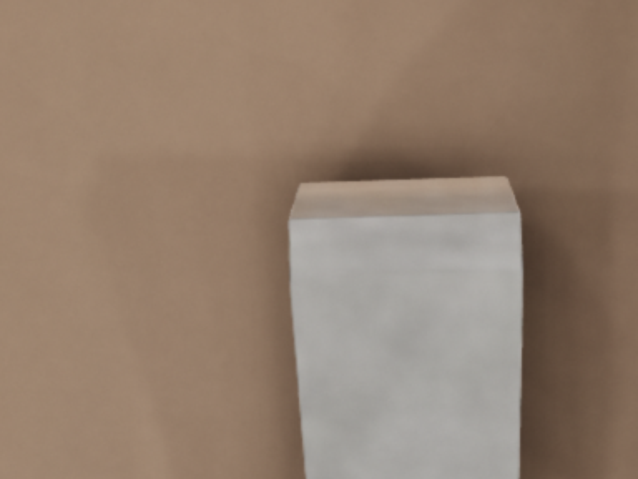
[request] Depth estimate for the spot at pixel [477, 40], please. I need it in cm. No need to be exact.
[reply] Maybe 16 centimetres.
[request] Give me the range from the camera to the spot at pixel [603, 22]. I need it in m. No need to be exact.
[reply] That's 0.16 metres.
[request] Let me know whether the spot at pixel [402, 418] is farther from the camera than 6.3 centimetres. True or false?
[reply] True.
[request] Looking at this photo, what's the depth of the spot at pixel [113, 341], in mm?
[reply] The depth is 175 millimetres.
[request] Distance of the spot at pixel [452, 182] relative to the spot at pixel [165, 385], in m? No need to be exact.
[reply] Approximately 0.05 metres.
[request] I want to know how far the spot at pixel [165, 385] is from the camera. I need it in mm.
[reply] Close to 177 millimetres.
